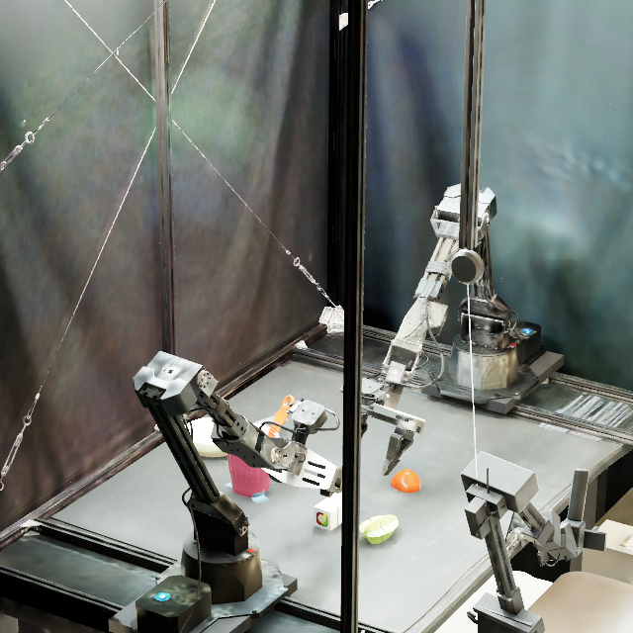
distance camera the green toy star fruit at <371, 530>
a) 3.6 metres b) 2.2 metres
a
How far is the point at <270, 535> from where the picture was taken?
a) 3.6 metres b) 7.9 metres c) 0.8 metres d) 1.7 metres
a
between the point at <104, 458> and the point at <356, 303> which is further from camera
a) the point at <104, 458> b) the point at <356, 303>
a
